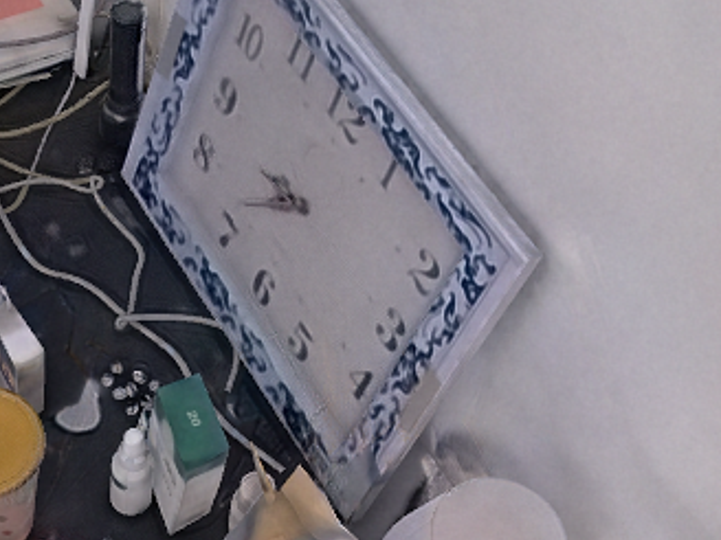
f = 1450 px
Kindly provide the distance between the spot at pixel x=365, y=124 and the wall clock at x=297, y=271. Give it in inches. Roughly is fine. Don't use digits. six inches
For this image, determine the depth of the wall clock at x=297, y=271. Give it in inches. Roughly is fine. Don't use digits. forty-three inches
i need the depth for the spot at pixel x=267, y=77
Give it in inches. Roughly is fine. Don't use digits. forty-two inches
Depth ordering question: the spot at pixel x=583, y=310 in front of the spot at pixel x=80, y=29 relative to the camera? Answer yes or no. yes
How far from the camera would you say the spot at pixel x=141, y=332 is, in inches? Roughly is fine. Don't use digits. forty-six inches
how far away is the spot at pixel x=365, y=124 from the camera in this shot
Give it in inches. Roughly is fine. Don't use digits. thirty-nine inches
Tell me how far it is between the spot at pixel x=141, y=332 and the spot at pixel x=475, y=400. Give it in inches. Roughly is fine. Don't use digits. eleven inches
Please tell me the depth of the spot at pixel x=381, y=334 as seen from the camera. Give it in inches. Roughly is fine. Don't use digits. forty-one inches
